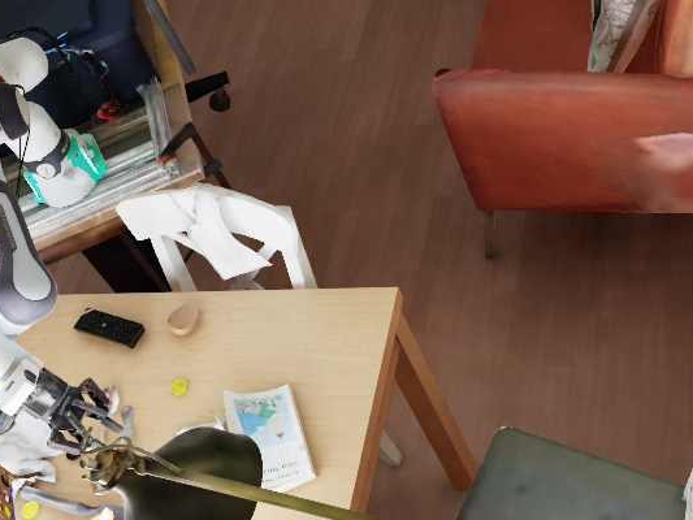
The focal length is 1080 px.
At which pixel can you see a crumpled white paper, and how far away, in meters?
(35, 467), 2.074 meters

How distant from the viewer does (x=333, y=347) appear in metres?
2.030

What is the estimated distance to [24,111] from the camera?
78.24 inches

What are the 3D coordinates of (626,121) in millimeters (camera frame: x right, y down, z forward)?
(615, -305, 2380)

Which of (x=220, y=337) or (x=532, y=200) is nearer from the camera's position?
(x=220, y=337)

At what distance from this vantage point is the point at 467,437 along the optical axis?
2.678m

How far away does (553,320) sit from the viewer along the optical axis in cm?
280.7

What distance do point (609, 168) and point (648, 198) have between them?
0.448 ft

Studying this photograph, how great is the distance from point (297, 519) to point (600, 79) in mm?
1168

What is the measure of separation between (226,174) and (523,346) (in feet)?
4.140

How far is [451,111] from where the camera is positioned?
2511 mm

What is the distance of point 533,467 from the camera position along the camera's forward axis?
2032 mm

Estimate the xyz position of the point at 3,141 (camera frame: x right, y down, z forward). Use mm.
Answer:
(-630, -218, 1998)

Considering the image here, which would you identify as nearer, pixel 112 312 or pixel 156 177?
pixel 112 312

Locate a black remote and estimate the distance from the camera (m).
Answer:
[99,321], 2.236 m

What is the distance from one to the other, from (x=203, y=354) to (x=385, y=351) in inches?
14.79

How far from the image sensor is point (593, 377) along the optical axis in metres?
2.666

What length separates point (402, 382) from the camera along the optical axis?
2230 millimetres

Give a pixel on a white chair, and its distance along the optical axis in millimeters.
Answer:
(165, 217), 2229 millimeters
